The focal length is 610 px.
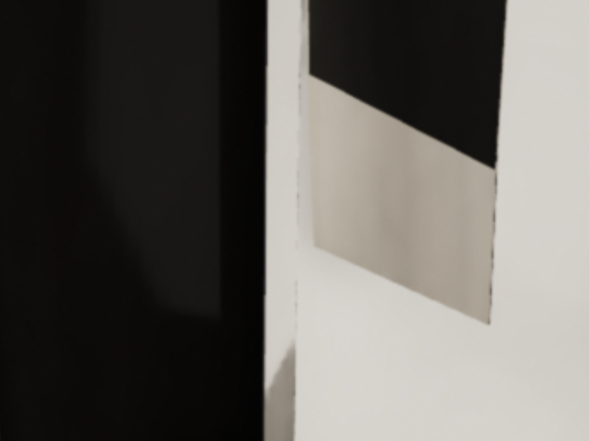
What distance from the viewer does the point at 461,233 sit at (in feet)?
0.353

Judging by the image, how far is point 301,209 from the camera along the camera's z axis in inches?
6.05

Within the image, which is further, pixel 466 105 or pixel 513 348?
pixel 513 348

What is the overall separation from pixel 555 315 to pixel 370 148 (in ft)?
0.363

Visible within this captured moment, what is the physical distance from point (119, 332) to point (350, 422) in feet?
0.275

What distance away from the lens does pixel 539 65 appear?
7.22 inches

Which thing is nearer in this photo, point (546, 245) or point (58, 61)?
point (58, 61)

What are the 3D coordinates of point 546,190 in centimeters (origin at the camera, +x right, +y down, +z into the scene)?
(7.7, -0.9, 19.2)

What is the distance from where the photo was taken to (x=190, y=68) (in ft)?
0.326

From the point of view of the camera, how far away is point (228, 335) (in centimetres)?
10.4

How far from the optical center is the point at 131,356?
0.112 meters

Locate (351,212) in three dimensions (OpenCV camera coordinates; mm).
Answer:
(13, -2, 139)

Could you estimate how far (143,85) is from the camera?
0.103 meters

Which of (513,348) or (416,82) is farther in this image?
(513,348)

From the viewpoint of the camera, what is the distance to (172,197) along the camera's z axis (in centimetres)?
10.4

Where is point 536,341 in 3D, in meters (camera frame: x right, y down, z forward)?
(0.077, 0.039, 0.200)

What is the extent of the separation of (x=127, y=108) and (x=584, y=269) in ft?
0.538

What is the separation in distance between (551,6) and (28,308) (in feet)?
0.537

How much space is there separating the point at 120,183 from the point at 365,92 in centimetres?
5.4

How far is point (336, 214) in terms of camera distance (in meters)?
0.145

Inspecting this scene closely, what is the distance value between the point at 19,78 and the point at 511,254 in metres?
0.146
